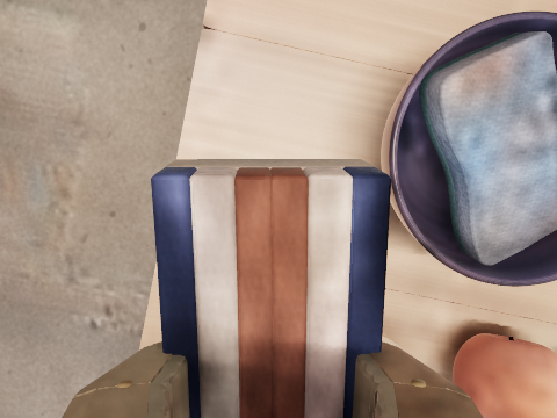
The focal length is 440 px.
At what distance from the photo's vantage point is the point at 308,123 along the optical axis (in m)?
0.307

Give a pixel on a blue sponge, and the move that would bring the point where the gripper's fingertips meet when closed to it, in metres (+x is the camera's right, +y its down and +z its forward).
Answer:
(469, 99), offset (0.097, -0.102, 0.083)

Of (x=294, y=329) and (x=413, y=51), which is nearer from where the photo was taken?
(x=294, y=329)

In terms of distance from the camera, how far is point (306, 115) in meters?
0.306

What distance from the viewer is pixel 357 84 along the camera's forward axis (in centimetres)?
30.5

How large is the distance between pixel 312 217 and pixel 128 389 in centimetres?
5.6

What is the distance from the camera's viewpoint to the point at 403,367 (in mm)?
107

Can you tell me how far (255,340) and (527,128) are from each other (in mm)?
200

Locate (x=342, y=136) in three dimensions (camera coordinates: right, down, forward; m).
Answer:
(0.045, -0.051, 0.309)

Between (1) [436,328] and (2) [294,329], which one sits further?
(1) [436,328]

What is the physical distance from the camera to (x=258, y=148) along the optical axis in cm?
30.7

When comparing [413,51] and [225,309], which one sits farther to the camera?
[413,51]

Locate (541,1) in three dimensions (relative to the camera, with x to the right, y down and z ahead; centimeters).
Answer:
(17.8, -14.0, 30.5)

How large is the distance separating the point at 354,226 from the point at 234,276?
0.104 feet

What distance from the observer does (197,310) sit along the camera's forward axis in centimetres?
11.1

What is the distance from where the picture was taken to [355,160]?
0.129 m

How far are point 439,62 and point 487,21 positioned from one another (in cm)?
3.5

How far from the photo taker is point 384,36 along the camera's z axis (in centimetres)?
30.2

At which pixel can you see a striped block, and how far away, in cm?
(252,254), 10.7 cm
